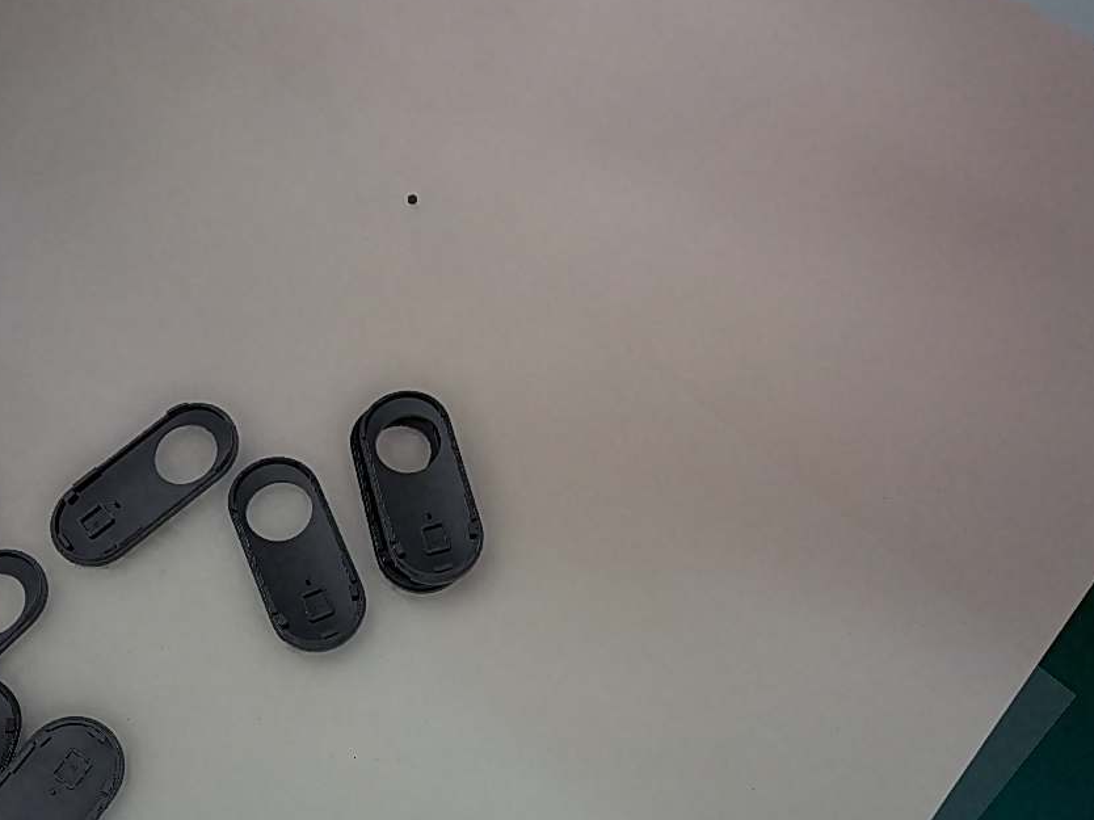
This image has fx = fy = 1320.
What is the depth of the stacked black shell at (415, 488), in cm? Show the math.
Physical size: about 1.4 cm
Endpoints: (375, 501), (466, 474)
Apparent size = sqrt((466 - 375)^2 + (501 - 474)^2) = 95 px
Distance = focal length * physical size / apparent size = 1320 * 1.4 / 95 = 19.5 cm
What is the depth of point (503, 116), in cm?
24.1
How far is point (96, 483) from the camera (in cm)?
20.3
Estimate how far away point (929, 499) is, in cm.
20.2
